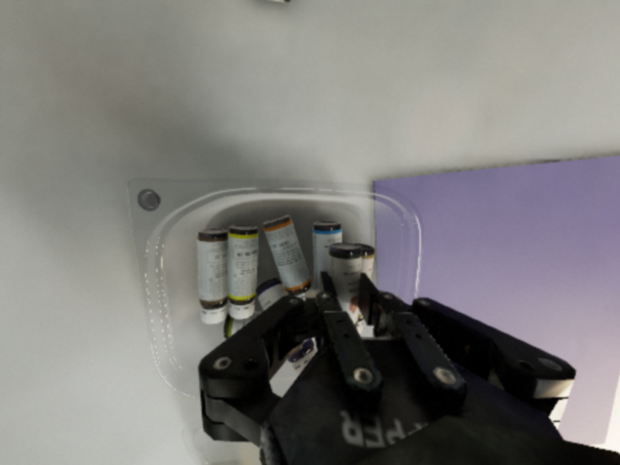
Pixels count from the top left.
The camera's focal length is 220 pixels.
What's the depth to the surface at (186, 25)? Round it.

16 centimeters

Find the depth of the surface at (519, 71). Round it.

17 centimeters

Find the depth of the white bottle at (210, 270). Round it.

17 centimeters

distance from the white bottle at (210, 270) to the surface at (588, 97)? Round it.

34 centimeters

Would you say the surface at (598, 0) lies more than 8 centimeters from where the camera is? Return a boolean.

True

